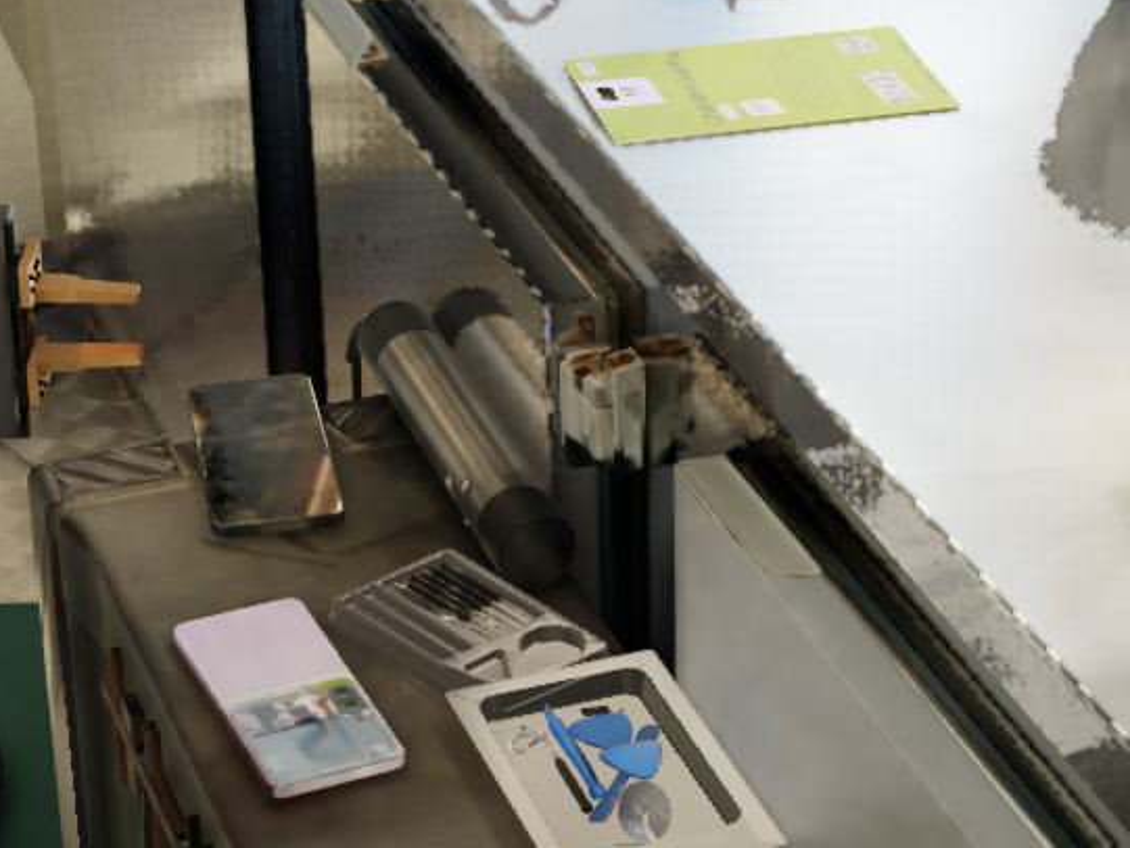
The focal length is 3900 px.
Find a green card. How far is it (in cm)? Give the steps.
Location: (752, 78)
Edges: (589, 102), (927, 66)
Apparent span = √((927 − 589)² + (102 − 66)²) = 340 px
True span ≈ 19.3 cm
Depth = focal length × true span / apparent span = 3900 × 19.3 / 340 = 221.4 cm
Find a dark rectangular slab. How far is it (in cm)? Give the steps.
Location: (280, 433)
Edges: (198, 468), (327, 443)
Apparent span = √((327 − 198)² + (468 − 443)²) = 131 px
True span ≈ 7.7 cm
Depth = focal length × true span / apparent span = 3900 × 7.7 / 131 = 229.2 cm
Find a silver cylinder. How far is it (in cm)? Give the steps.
Location: (420, 372)
Edges: (434, 466), (498, 420)
Apparent span = √((498 − 434)² + (466 − 420)²) = 79 px
True span ≈ 4.4 cm
Depth = focal length × true span / apparent span = 3900 × 4.4 / 79 = 217.2 cm
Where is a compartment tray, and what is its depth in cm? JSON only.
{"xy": [441, 661], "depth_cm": 203.4}
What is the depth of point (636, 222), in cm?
201.0
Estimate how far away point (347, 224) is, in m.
2.476
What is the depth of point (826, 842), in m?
1.828
